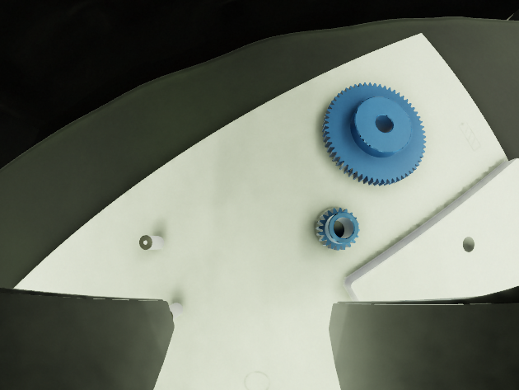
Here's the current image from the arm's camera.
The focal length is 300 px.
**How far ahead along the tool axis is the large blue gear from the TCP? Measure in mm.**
The approach-axis offset between the TCP and the large blue gear is 87 millimetres.

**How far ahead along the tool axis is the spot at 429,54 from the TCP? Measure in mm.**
The approach-axis offset between the TCP and the spot at 429,54 is 147 millimetres.

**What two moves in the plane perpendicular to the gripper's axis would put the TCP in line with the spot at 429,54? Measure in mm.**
To center the spot at 429,54 on the tool axis, the gripper moves 118 millimetres right and 91 millimetres up.

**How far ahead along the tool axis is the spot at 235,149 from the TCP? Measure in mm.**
The approach-axis offset between the TCP and the spot at 235,149 is 105 millimetres.

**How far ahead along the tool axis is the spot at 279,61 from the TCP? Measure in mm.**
The approach-axis offset between the TCP and the spot at 279,61 is 135 millimetres.

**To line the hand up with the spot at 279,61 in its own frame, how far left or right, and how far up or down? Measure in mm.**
Aligning the claw with the spot at 279,61 in the tool frame takes 11 millimetres right and 75 millimetres up.

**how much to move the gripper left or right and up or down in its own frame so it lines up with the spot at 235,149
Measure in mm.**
The sideways and vertical offset from the gripper's axis to the spot at 235,149 is 15 millimetres left and 23 millimetres up.

